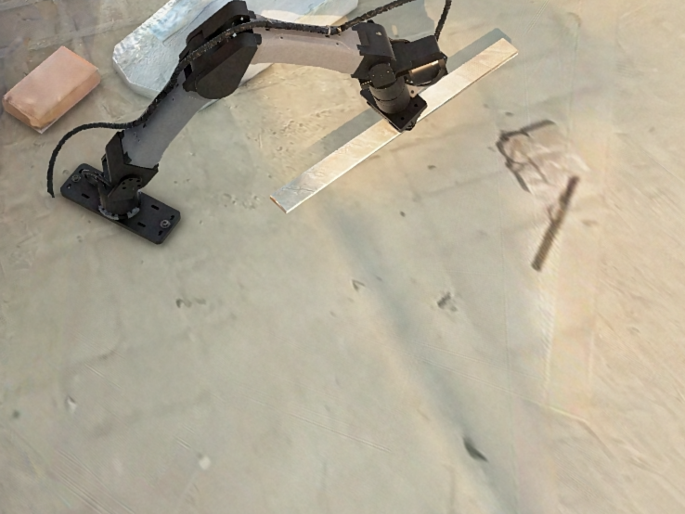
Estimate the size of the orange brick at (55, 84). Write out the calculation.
True size ≈ 15.5 cm
Opposite edges: (17, 118), (85, 60)
Apparent size = √((85 − 17)² + (118 − 60)²) = 89 px
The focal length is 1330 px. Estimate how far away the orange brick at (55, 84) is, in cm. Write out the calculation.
Depth = focal length × true size / apparent size = 1330 × 15.5 / 89 = 231.6 cm
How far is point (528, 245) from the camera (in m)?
2.257
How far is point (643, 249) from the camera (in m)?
2.275
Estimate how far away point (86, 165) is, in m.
2.239
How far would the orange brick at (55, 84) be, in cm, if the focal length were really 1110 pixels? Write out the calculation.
Depth = focal length × true size / apparent size = 1110 × 15.5 / 89 = 193.3 cm
